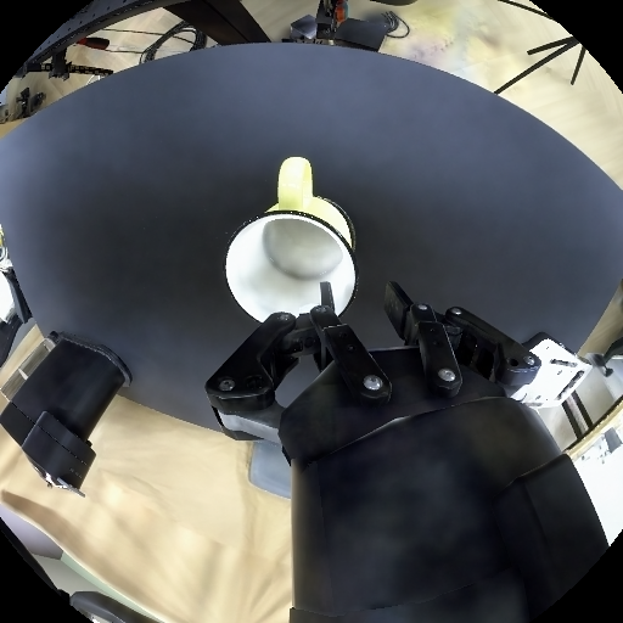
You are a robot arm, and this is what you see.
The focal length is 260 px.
Between the surface at (490, 110) and the black coffee machine at (68, 409), the nearer to the camera turns out to be the surface at (490, 110).
From the camera's viewpoint, the closer of the surface at (281, 342) and the surface at (288, 213) is the surface at (281, 342).
Measured from the camera, the surface at (492, 99) is fifteen centimetres away.
Measured from the camera, the closer of the surface at (546, 351) and the surface at (453, 332) is the surface at (453, 332).
